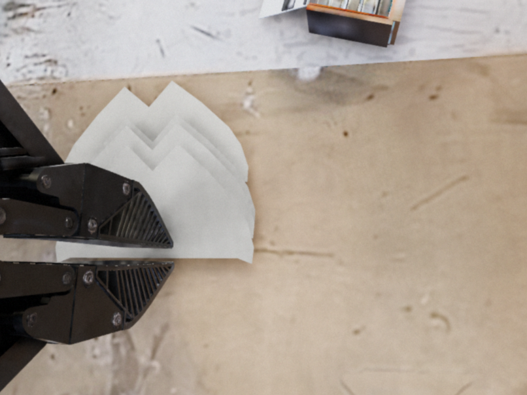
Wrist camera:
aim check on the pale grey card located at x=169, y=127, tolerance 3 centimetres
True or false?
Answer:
False
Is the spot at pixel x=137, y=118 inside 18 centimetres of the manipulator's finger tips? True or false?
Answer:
True
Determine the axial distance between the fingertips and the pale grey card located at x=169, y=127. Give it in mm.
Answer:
5 millimetres
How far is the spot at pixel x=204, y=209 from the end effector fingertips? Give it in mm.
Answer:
35 millimetres
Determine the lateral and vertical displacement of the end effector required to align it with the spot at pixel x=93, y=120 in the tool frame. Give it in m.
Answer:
Left 0.04 metres and up 0.07 metres
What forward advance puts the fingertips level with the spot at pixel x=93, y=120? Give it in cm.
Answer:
1 centimetre
